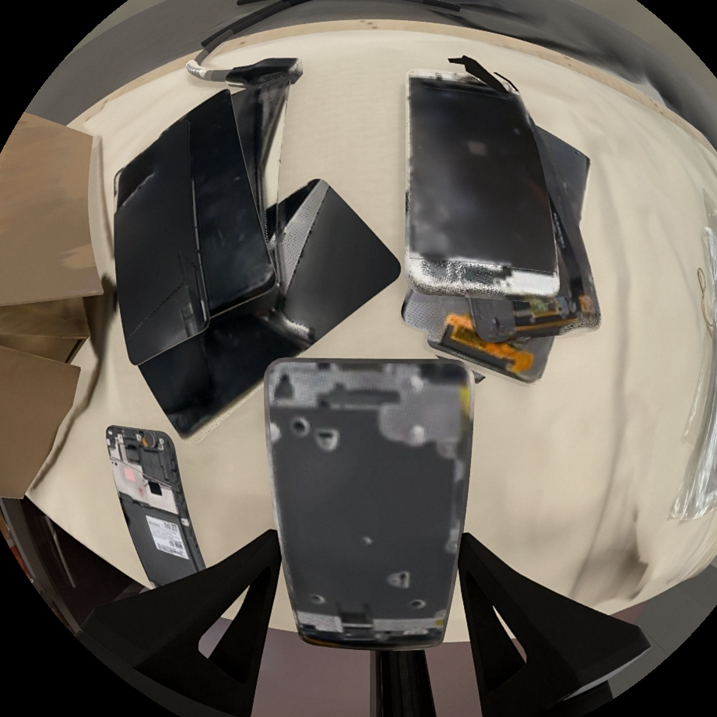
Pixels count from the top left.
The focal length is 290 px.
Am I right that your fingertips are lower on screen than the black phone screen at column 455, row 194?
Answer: Yes.
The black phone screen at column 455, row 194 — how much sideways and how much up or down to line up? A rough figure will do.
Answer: Right: 4cm, up: 14cm.
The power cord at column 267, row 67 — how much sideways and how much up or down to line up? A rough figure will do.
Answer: Left: 7cm, up: 26cm.
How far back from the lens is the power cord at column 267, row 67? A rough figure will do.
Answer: 13cm.
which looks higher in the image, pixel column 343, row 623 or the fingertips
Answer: The fingertips.
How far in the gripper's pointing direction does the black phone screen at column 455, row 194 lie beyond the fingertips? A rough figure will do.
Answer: 6cm.
